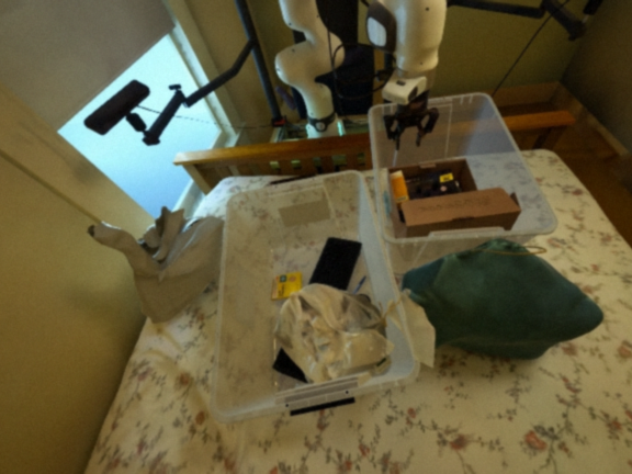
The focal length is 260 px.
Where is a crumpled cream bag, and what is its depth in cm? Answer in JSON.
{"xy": [326, 316], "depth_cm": 63.9}
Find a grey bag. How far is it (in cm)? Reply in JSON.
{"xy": [191, 263], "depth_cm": 69.8}
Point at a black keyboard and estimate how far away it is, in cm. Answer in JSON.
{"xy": [336, 257], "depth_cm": 87.2}
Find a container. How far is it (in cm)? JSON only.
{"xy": [248, 350], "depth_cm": 63.0}
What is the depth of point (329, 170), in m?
1.16
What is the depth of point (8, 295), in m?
0.63
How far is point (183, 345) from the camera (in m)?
0.73
